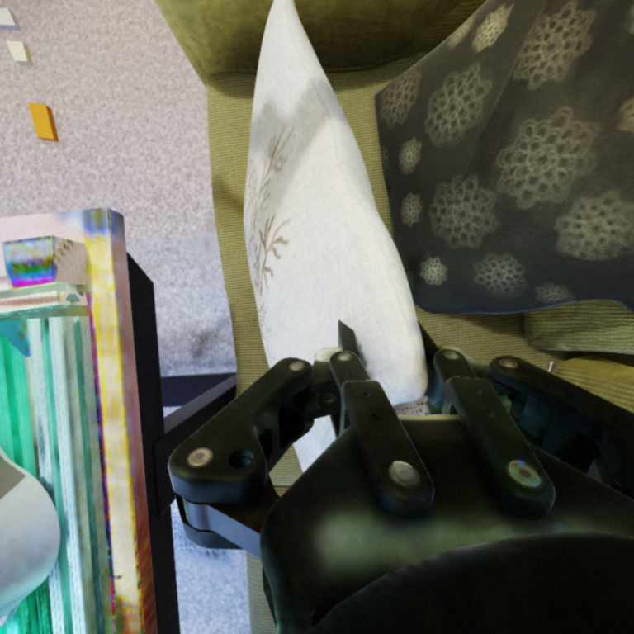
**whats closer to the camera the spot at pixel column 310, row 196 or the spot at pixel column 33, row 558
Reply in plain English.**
The closer one is the spot at pixel column 310, row 196.

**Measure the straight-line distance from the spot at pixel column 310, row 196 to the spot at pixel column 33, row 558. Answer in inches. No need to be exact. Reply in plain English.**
Close to 16 inches.

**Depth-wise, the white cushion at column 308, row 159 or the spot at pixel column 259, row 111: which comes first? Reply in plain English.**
It's the white cushion at column 308, row 159.

